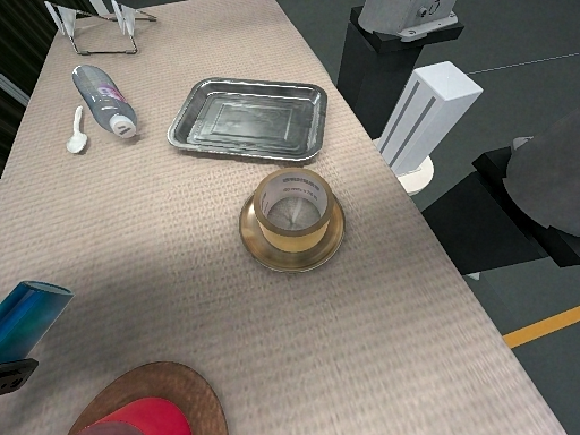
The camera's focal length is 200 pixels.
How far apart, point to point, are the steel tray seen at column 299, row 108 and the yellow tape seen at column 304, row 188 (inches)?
7.8 inches.

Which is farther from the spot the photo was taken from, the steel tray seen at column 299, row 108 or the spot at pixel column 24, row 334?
The steel tray seen at column 299, row 108.

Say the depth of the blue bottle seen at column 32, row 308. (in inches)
6.8 inches.

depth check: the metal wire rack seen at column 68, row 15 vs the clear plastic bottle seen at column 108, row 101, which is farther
The metal wire rack.

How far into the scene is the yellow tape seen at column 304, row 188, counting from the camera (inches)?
10.5 inches.

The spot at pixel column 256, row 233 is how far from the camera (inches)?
10.6 inches.

